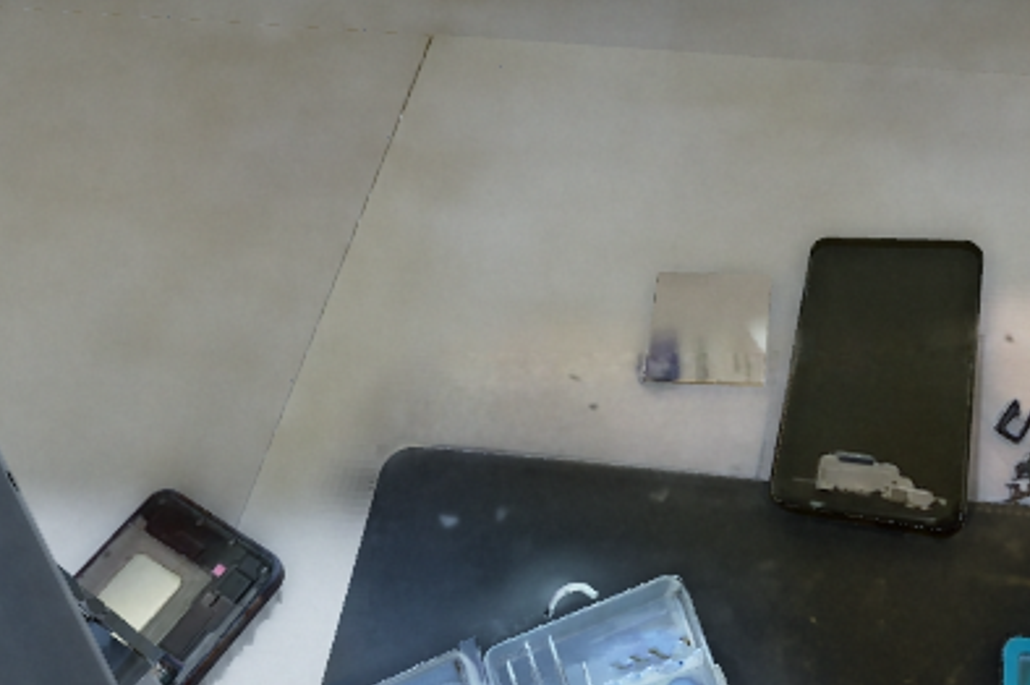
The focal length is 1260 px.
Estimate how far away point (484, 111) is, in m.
0.645
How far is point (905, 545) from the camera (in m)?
0.487
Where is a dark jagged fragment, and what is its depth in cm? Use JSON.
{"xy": [1028, 471], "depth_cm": 50.4}
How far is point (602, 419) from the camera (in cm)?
53.0
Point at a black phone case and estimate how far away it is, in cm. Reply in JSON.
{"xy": [853, 364], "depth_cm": 53.6}
